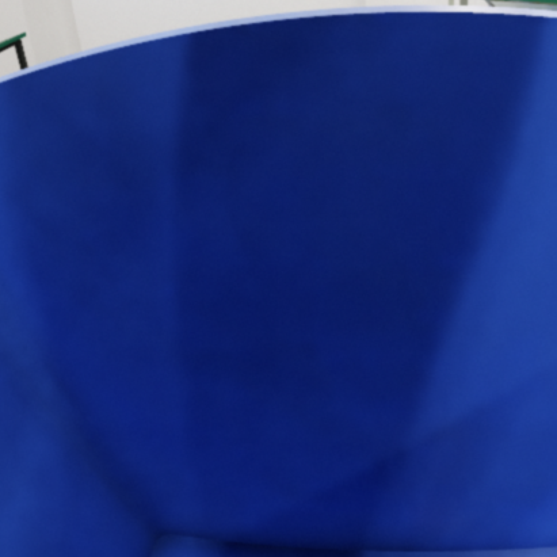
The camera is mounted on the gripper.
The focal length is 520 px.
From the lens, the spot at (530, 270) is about 0.068 meters away.
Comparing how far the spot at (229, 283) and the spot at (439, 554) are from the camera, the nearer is the spot at (229, 283).
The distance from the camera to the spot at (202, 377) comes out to 0.097 meters.
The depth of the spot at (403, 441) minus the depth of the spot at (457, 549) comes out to -0.027 meters.
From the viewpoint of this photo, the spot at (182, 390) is 0.101 meters away.
